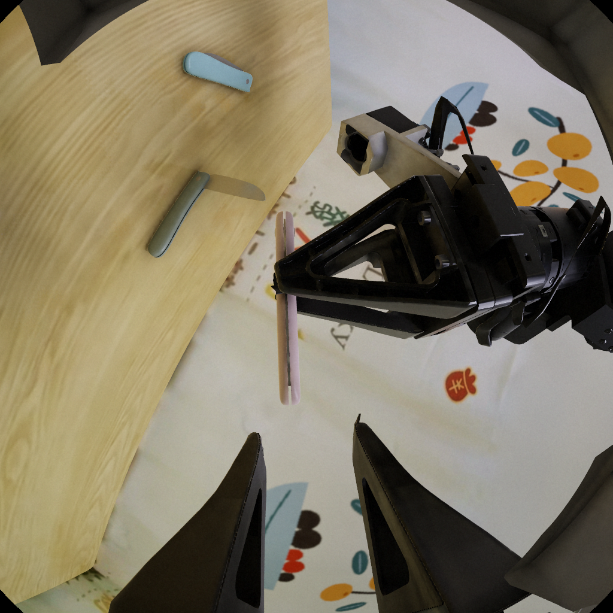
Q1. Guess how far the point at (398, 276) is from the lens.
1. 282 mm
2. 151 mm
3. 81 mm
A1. 2.

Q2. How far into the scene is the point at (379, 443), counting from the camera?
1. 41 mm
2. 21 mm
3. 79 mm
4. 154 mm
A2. 3.

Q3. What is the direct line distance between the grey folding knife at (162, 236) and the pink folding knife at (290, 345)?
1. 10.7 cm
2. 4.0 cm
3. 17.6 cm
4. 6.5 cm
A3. 3.

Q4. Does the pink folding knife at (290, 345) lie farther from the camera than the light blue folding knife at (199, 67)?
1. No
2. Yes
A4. 1.

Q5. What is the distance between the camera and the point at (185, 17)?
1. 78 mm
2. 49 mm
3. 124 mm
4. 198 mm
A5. 3.

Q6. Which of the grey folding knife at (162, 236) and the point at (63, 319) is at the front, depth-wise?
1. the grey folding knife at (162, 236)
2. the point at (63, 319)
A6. 2.

